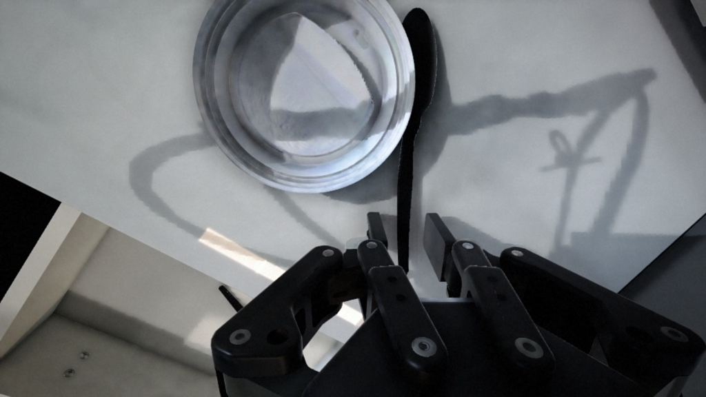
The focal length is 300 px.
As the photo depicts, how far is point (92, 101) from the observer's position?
13.3 centimetres

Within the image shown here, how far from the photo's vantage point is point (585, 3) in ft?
0.51

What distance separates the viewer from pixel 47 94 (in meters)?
0.13

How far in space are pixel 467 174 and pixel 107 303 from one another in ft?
1.29

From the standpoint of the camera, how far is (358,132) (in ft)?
0.51

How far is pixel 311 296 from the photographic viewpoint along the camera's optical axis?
12.8cm

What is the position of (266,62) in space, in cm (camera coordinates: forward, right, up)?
(13.7, -4.0, 6.3)

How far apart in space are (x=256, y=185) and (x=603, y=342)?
0.498 feet

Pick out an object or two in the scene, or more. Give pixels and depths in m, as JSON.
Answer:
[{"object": "small round container", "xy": [325, 95], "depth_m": 0.146}]

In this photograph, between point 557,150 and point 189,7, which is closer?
point 189,7

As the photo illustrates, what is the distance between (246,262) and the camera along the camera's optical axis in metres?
0.17

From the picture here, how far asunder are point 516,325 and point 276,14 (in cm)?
14.9

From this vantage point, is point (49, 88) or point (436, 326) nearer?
point (436, 326)

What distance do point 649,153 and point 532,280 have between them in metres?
0.15

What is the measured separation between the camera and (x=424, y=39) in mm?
138

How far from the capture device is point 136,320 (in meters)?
0.34

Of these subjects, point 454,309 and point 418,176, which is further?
point 418,176

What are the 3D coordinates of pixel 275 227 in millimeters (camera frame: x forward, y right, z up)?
(168, -44, -16)
